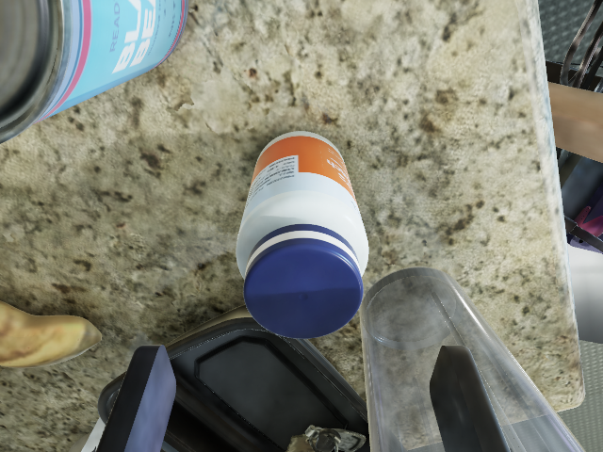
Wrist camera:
distance camera the spot at [309, 194]
Use inches. 5.4
I'd like the distance from the camera to the spot at [276, 55]. Use inches. 7.5
whether the spot at [172, 153] is farther from the viewer than the spot at [239, 410] Nope
Compute the depth of the spot at [215, 350] in camera coordinates. Use inches. 11.2
